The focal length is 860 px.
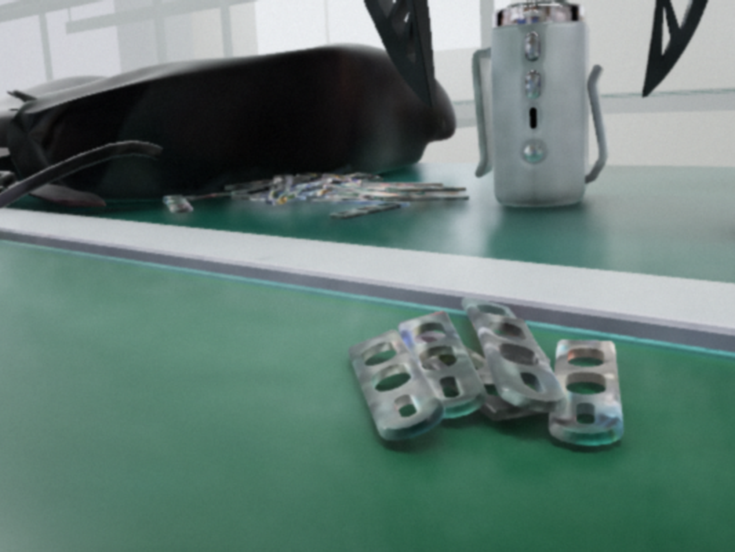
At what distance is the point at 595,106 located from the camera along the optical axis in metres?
0.363

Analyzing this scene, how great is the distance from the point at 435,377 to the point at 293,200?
291 millimetres

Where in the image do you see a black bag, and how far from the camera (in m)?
(302,95), 0.469 m

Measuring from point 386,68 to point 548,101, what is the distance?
0.198m

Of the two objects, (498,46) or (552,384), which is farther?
(498,46)

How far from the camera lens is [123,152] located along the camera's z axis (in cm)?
41.6

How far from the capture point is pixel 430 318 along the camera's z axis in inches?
6.64

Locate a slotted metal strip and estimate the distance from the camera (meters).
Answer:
(395, 422), 0.123 meters

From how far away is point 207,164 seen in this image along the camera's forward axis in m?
0.448

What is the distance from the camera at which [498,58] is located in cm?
35.5

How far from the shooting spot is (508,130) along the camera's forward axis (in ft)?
1.169

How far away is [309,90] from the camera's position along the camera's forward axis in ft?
1.545

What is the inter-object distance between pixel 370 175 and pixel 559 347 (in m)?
0.336

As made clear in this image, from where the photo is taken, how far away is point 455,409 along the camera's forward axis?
0.420 ft

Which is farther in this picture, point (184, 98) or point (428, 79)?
point (184, 98)

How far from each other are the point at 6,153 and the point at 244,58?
0.621 feet

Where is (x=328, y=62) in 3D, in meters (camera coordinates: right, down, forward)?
(-0.021, -0.118, 0.476)

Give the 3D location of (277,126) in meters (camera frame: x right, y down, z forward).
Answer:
(-0.048, -0.080, 0.461)

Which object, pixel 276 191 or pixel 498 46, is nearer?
pixel 498 46
